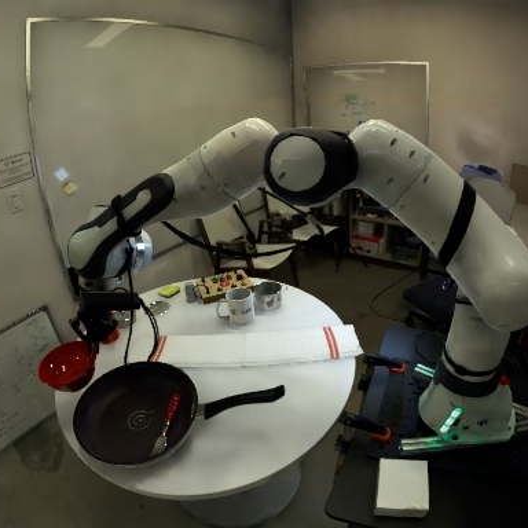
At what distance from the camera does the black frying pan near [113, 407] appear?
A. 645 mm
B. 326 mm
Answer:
A
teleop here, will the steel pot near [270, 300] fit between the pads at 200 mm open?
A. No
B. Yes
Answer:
B
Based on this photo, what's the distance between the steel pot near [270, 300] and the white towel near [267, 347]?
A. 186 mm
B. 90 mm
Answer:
A
